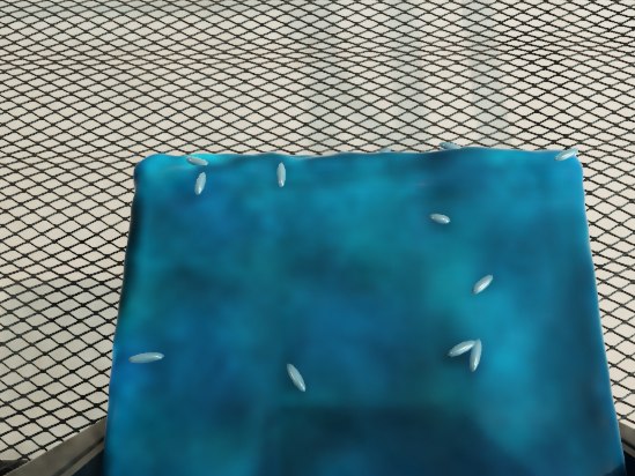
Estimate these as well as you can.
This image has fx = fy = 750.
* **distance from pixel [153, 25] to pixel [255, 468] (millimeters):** 289
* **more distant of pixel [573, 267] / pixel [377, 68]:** pixel [377, 68]
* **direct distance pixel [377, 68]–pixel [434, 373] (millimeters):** 251
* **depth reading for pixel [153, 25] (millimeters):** 336
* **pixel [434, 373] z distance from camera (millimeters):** 85
